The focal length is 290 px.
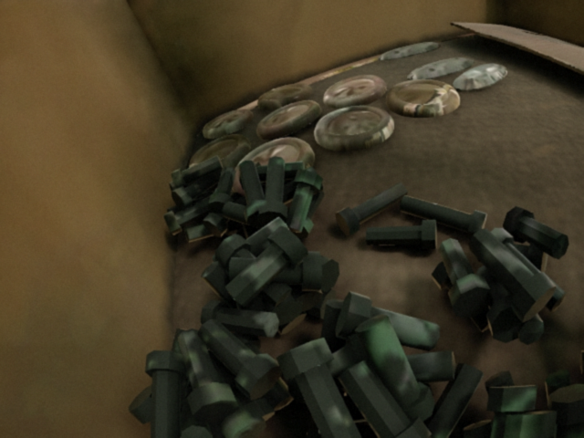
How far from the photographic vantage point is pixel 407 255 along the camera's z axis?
83mm

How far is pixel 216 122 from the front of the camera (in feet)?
0.69

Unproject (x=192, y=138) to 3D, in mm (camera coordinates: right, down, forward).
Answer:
(-78, -63, 212)

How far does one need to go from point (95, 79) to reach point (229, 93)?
0.14 meters

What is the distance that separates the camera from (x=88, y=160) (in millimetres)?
79

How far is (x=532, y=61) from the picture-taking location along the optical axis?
0.15 m

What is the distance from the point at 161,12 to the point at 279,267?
219mm

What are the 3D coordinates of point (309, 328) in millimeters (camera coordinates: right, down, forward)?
(5, 31, 78)

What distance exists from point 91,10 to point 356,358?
193mm

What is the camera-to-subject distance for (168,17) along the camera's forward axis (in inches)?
6.73

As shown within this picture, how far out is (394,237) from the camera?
0.271ft

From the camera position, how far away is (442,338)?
0.06 metres

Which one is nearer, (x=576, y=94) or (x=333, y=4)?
(x=576, y=94)

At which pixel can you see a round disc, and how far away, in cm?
(351, 89), 17.4 cm

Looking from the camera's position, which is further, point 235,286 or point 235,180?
point 235,180

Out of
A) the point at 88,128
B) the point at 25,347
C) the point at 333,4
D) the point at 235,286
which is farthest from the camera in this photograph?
the point at 333,4

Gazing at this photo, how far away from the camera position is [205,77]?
209mm

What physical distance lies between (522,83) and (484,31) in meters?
0.08
